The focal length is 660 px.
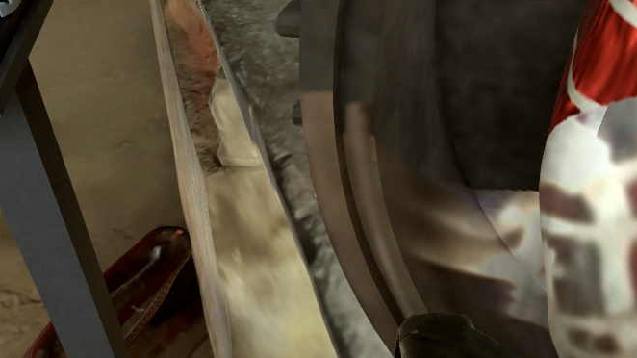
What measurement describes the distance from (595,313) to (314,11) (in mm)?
63

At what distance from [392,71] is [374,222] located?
0.025 meters

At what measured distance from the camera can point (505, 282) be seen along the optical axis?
147 mm

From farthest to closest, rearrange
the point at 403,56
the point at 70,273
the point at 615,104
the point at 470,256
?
1. the point at 70,273
2. the point at 470,256
3. the point at 403,56
4. the point at 615,104

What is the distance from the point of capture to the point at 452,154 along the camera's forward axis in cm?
14.0

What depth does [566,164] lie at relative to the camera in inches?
3.80

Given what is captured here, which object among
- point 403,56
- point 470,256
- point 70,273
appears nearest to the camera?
point 403,56

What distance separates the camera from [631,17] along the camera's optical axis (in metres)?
0.082

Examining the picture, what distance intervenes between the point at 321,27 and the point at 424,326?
4.1 centimetres

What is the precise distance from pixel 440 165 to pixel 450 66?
0.76 inches

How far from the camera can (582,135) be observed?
92mm

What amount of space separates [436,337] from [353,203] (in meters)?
0.040

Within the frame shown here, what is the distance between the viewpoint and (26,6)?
457 mm

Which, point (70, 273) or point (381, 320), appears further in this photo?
point (70, 273)

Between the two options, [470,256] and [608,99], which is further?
[470,256]

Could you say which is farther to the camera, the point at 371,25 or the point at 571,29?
the point at 571,29

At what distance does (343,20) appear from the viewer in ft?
0.298

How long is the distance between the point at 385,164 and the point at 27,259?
0.518 metres

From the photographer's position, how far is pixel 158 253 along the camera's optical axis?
37.89 inches

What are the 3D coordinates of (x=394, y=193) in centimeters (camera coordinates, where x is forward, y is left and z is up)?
(11.1, -1.3, -0.3)

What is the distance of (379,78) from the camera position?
0.097m

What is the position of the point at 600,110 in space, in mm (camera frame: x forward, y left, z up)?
(89, -37, 9)

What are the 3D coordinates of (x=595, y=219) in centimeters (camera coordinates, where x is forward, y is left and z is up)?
(9.6, -4.0, -0.6)
